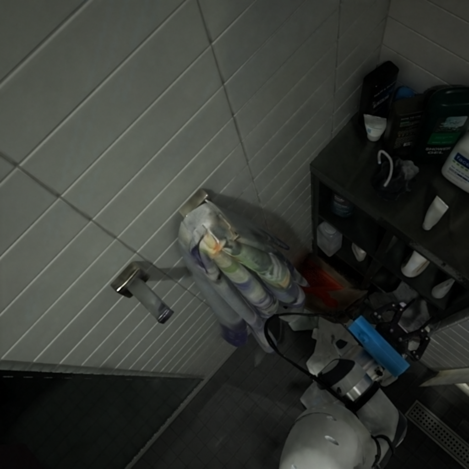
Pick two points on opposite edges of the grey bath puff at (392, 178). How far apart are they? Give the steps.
Actual size: about 8.6 cm
Edge pixels: (385, 200), (400, 158)
Size in pixels = sqrt((400 - 385)^2 + (200 - 158)^2) = 45 px
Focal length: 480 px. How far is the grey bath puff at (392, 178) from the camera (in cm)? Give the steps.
Depth = focal length * actual size / size in pixels = 480 * 8.6 / 45 = 91.7 cm
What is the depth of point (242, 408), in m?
1.818
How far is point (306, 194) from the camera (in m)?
1.197
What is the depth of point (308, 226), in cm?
144.3
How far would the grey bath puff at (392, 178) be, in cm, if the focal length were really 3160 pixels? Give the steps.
Depth = focal length * actual size / size in pixels = 3160 * 8.6 / 45 = 603.9 cm
